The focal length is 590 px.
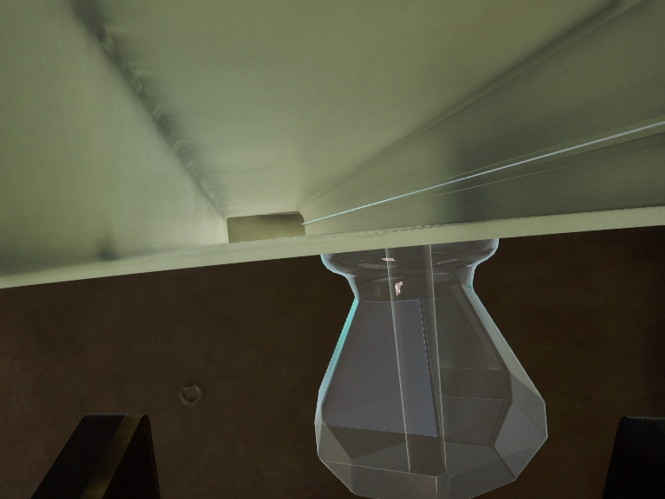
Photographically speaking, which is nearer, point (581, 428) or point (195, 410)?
point (195, 410)

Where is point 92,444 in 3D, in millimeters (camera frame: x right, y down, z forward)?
(-25, 20, 61)

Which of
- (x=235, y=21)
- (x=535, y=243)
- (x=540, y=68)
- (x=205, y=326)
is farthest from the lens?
(x=535, y=243)

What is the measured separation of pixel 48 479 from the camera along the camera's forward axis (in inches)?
2.21

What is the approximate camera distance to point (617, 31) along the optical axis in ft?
0.21

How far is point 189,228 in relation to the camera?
0.444ft

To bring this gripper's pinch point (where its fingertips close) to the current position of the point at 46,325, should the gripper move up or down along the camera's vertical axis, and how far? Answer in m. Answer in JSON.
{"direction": "down", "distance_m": 0.046}

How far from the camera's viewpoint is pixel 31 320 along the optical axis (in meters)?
0.56

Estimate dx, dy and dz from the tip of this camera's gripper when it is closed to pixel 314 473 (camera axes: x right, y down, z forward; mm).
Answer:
(-24, 203, 526)

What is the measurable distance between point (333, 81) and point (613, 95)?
0.04 m

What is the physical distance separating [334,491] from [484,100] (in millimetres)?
576

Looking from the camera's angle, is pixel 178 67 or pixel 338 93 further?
pixel 338 93

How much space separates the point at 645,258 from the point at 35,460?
0.66m

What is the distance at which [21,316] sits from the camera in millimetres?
556

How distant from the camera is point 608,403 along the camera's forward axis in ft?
2.12

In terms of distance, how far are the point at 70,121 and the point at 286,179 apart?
0.18 meters

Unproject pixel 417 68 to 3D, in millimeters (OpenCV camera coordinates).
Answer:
(12, -25, 81)

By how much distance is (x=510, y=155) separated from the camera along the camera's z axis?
3.89 inches

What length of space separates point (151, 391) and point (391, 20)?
0.57 meters

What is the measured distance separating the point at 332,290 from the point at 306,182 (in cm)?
36.5

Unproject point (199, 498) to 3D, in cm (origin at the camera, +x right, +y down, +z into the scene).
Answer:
(-13.2, 24.8, 58.4)

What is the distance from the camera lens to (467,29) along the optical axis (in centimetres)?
6.7

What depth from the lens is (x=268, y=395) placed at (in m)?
0.59

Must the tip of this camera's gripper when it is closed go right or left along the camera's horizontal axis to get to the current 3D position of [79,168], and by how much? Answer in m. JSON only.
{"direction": "left", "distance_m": 0.025}

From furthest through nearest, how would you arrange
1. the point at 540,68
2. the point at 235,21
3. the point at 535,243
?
the point at 535,243 > the point at 540,68 > the point at 235,21

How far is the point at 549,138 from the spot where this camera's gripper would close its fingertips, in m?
0.05

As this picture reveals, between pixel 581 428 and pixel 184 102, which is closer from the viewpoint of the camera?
pixel 184 102
